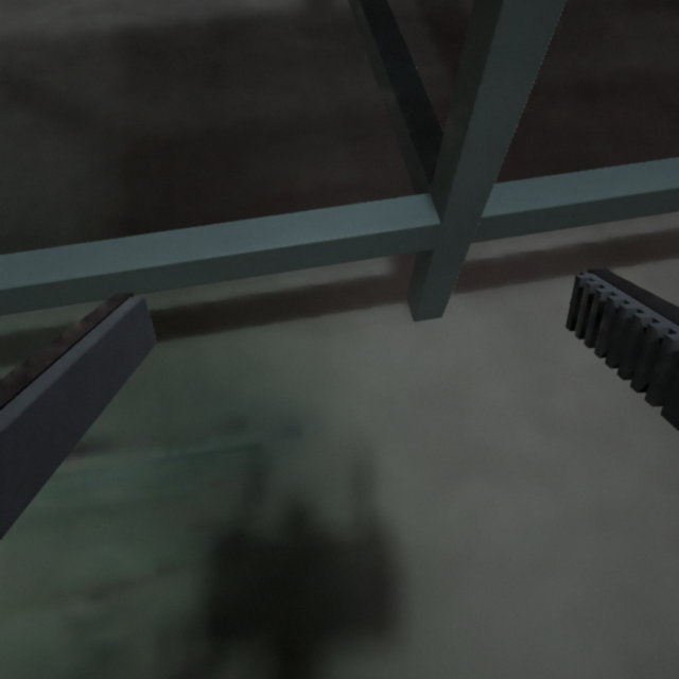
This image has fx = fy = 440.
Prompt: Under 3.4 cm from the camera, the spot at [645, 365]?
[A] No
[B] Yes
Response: A

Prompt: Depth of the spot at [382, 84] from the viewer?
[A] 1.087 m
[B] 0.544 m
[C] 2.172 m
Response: B

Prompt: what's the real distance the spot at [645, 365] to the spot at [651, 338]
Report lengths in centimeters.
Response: 0.5 cm.

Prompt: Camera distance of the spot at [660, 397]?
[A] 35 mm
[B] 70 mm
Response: B

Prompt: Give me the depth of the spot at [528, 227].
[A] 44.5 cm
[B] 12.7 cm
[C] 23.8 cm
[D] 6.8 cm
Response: A

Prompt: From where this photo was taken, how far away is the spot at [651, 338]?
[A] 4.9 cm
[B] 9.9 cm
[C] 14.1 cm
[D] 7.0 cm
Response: D

